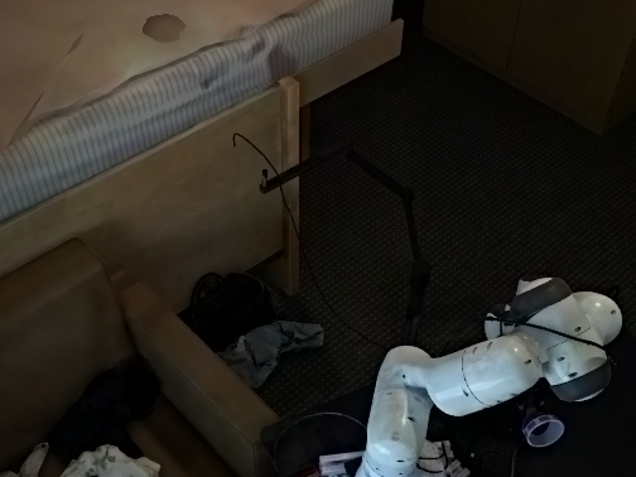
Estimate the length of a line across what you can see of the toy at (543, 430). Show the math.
Actual size ~ 8.9 cm
Edge pixels: (523, 418), (557, 439)
Apparent size = sqrt((557 - 523)**2 + (439 - 418)**2) = 40 px
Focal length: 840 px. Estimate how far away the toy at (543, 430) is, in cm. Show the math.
Depth = focal length * actual size / apparent size = 840 * 8.9 / 40 = 186.9 cm
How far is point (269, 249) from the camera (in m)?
2.966
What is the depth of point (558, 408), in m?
2.064
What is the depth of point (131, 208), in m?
2.376
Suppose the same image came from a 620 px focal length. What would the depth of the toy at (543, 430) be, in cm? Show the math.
Depth = focal length * actual size / apparent size = 620 * 8.9 / 40 = 137.9 cm
